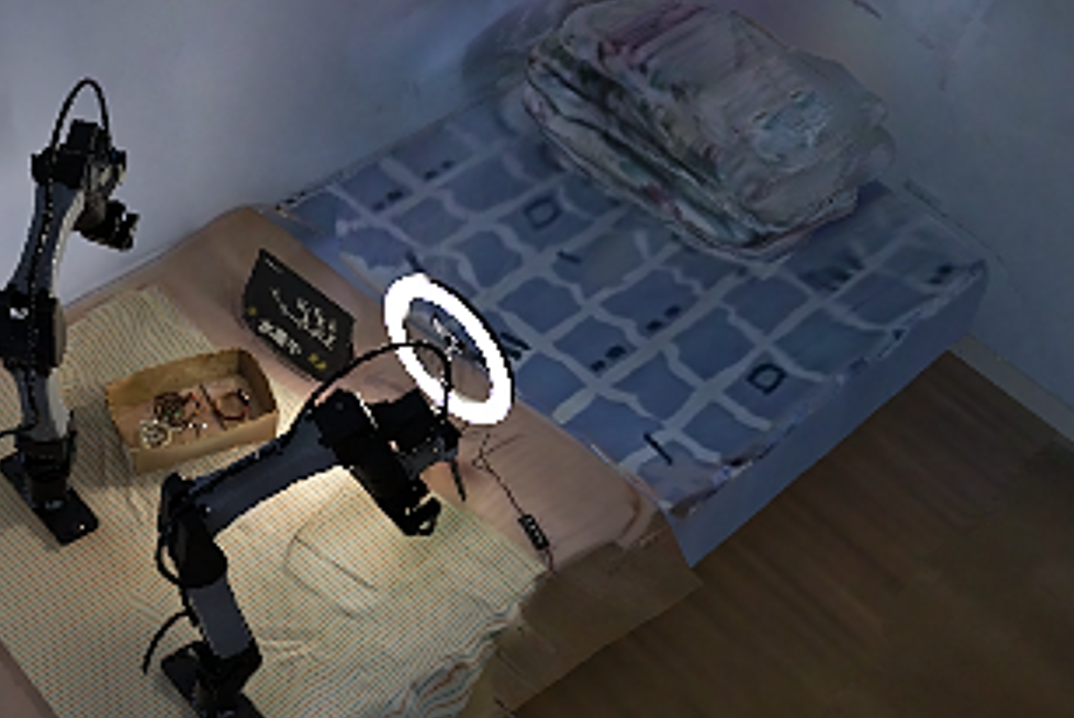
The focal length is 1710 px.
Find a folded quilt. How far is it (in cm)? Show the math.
Position in the image: (704, 152)
Edges: (563, 23), (853, 210)
Size in the image = √((853 − 563)² + (210 − 23)²) = 345 px
Actual size ≈ 67.6 cm
Depth = focal length × actual size ÷ size in the image = 1710 × 67.6 ÷ 345 = 335.1 cm
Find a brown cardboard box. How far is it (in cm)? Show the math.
Position in the image: (236, 366)
Edges: (116, 429), (272, 385)
Size in the image = √((272 − 116)² + (429 − 385)²) = 162 px
Actual size ≈ 26.1 cm
Depth = focal length × actual size ÷ size in the image = 1710 × 26.1 ÷ 162 = 275.5 cm
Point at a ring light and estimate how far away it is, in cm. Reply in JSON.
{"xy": [502, 380], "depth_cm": 245.5}
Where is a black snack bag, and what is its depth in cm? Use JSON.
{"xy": [278, 288], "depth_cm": 293.3}
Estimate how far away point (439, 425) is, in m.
2.200
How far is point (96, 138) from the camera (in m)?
2.536
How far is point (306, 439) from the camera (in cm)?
212.3
